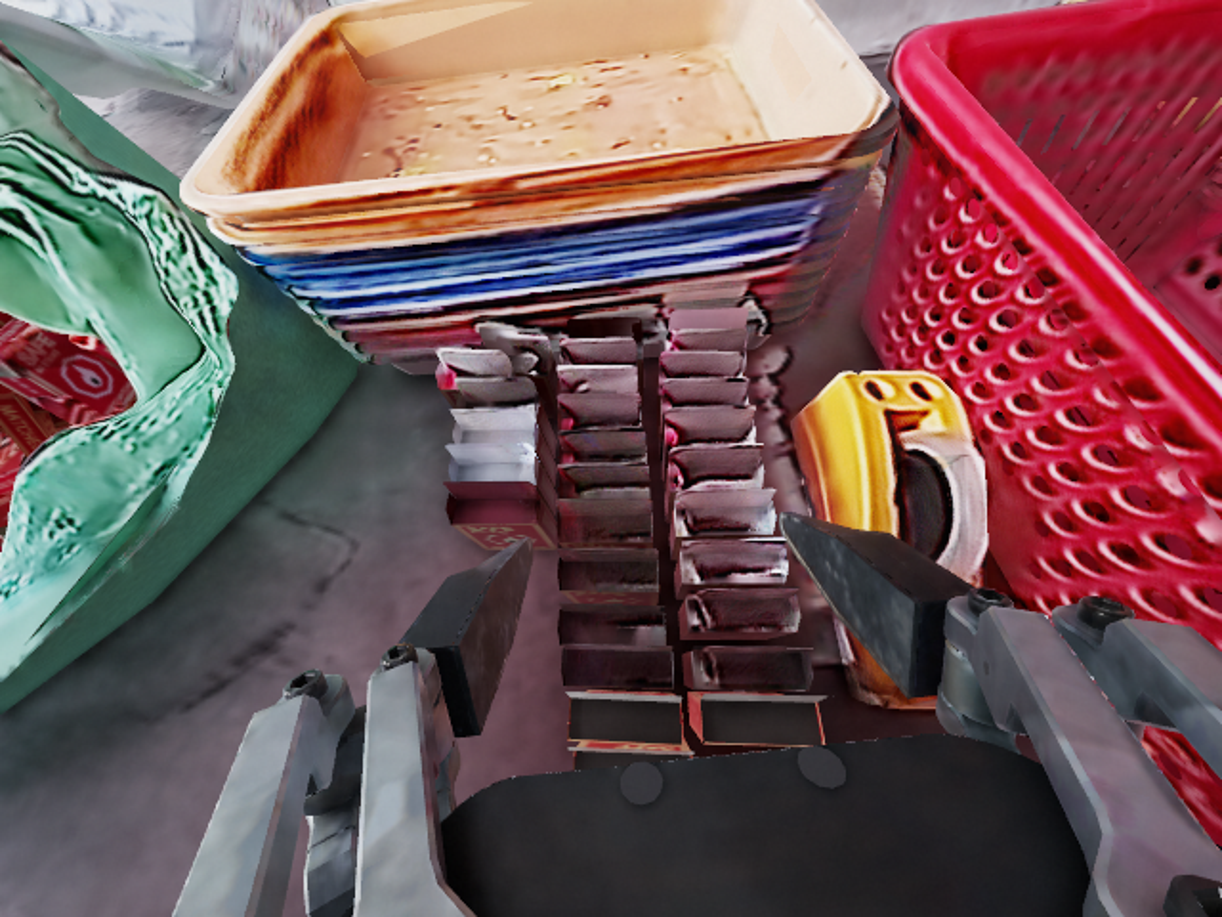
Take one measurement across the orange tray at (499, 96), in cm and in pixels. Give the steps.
Actual size ≈ 42.9 cm
Opposite edges: (227, 119), (859, 58)
Size in pixels = √((859 − 227)² + (119 − 58)²) = 635 px
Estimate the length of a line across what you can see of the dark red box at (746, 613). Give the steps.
Actual size ≈ 7.4 cm
Opposite edges: (678, 615), (799, 612)
Size in pixels = √((799 − 678)² + (615 − 612)²) = 121 px
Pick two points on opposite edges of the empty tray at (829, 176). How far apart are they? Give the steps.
Actual size ≈ 38.8 cm
Opposite edges: (215, 235), (874, 168)
Size in pixels = √((874 − 215)² + (235 − 168)²) = 662 px
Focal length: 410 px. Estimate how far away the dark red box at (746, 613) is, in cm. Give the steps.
Depth = focal length × actual size ÷ size in pixels = 410 × 7.4 ÷ 121 = 25.1 cm
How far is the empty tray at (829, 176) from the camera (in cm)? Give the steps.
Depth = focal length × actual size ÷ size in pixels = 410 × 38.8 ÷ 662 = 24.0 cm
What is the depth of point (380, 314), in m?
0.319
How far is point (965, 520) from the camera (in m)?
0.218
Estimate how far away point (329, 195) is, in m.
0.225
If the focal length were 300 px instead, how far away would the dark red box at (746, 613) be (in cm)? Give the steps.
Depth = focal length × actual size ÷ size in pixels = 300 × 7.4 ÷ 121 = 18.3 cm
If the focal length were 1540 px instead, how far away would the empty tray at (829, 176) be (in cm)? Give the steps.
Depth = focal length × actual size ÷ size in pixels = 1540 × 38.8 ÷ 662 = 90.3 cm
